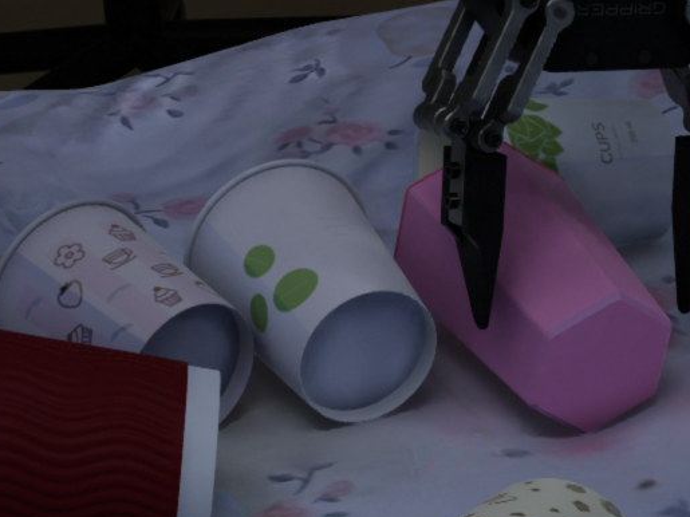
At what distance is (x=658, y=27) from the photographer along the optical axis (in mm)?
854

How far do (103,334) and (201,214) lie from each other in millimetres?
75

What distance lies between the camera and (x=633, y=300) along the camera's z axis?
85.9 cm

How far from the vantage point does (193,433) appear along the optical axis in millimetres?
788

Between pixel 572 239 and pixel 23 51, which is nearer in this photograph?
pixel 572 239

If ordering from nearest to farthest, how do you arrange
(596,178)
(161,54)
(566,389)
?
(566,389), (596,178), (161,54)

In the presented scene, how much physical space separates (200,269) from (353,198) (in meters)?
0.06

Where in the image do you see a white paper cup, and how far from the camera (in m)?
(377,342), 0.879 m

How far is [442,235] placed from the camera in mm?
903

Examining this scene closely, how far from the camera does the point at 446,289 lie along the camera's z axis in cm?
90.4

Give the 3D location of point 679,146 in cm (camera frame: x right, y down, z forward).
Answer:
(11.4, -3.8, 88.9)

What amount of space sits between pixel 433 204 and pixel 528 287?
2.36 inches

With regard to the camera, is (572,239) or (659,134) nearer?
(572,239)

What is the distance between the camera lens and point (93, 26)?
7.955 ft

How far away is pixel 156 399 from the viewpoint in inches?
31.12

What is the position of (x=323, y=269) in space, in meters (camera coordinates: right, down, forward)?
(-0.007, 0.004, 0.872)

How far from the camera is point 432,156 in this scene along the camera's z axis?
3.307ft

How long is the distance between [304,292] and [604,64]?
124mm
